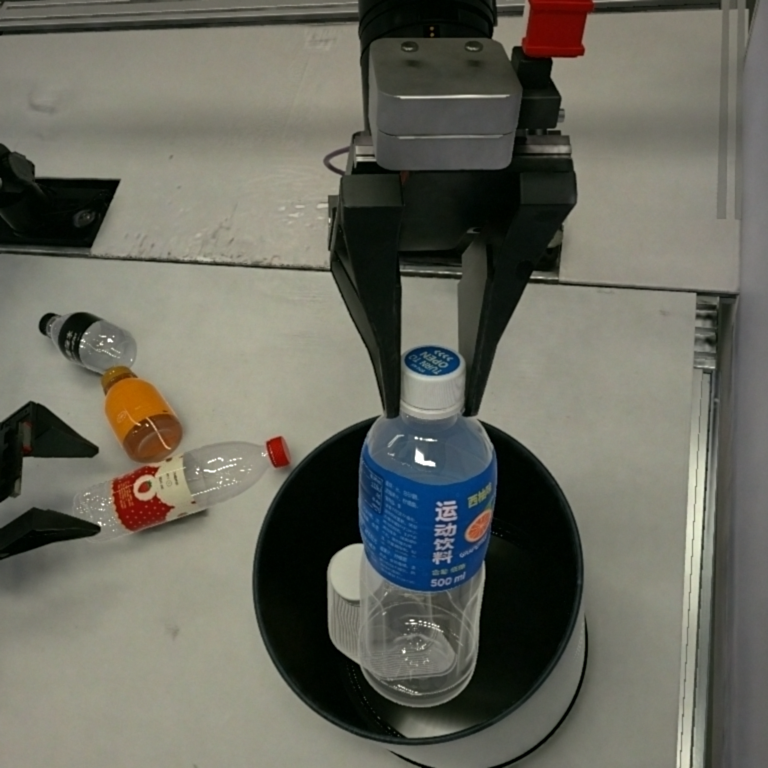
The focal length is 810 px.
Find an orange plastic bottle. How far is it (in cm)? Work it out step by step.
Location: (152, 421)
Edge pixels: (114, 432), (164, 399)
Size in the image = sqrt((164 - 114)^2 + (432 - 399)^2) = 60 px
Actual size: about 6.3 cm
Depth = focal length * actual size / size in the image = 810 * 6.3 / 60 = 85.0 cm
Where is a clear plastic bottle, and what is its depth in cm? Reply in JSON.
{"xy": [405, 527], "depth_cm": 37.3}
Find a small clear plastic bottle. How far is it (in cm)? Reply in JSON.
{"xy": [101, 352], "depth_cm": 91.8}
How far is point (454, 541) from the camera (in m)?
0.376
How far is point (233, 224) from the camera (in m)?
1.045
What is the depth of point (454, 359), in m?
0.358
